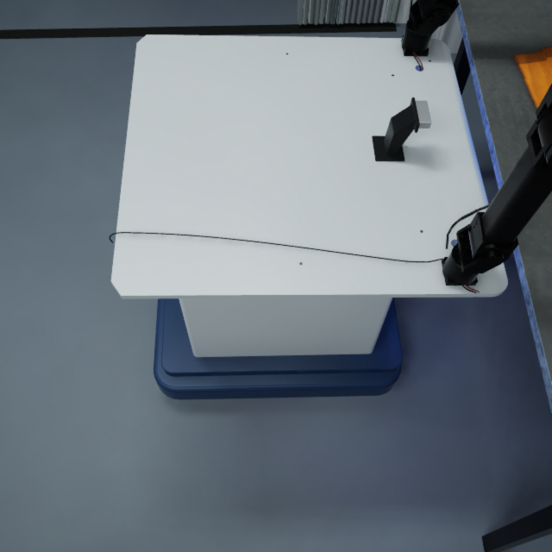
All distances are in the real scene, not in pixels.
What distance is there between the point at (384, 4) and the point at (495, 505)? About 190 cm.
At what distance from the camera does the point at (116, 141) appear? About 228 cm.
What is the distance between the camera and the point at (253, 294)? About 111 cm.
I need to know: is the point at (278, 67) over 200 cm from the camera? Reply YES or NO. NO.
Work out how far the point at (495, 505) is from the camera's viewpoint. About 167 cm.
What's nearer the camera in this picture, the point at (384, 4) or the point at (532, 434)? The point at (532, 434).
